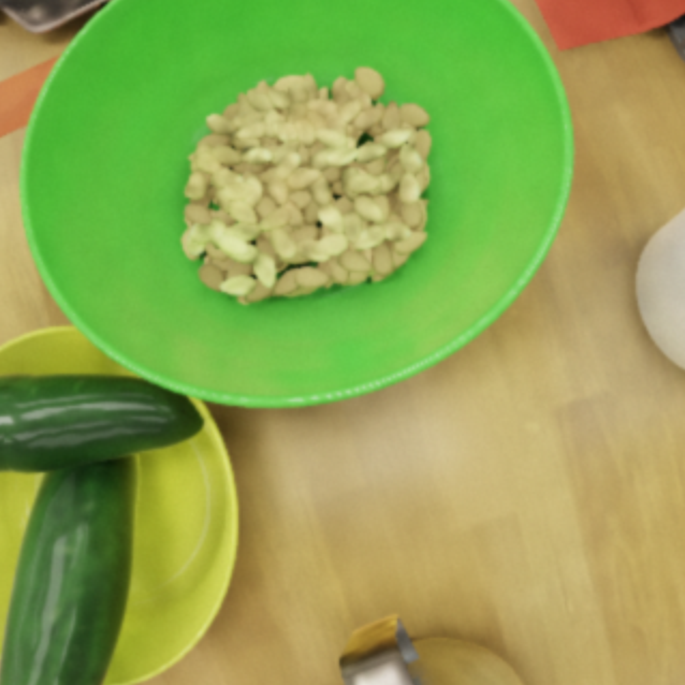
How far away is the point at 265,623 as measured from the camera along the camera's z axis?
0.21 metres

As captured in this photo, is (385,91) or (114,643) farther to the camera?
(385,91)

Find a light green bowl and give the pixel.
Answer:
[196,44]

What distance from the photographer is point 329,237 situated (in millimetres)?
213

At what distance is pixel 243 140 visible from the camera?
223mm

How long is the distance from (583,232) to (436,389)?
0.09m

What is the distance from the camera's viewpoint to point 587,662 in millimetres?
203

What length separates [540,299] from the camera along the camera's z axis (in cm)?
22.4

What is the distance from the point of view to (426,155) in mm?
221

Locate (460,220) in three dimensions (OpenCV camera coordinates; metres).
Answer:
(0.039, -0.043, 0.210)

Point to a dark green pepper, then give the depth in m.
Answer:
(61, 439), 0.171 m

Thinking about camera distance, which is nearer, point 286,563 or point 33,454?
point 33,454

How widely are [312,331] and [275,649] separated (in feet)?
0.39

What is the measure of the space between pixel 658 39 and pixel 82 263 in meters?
0.25

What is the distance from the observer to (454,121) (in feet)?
0.69

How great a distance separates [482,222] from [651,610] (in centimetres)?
16.1

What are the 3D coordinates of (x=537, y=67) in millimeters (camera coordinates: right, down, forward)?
(54, -84, 167)

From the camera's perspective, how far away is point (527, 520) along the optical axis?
21.3cm

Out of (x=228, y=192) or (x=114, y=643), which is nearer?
(x=114, y=643)
